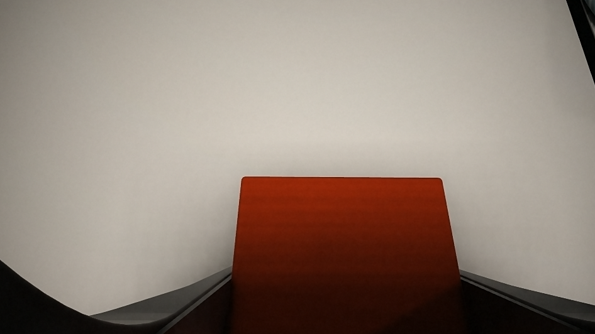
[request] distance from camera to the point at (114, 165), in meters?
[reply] 0.20 m
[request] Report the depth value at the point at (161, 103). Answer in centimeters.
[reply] 21 cm
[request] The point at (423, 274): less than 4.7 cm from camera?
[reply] no
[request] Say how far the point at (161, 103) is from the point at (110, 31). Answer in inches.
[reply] 2 in
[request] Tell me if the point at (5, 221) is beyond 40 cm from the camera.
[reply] no
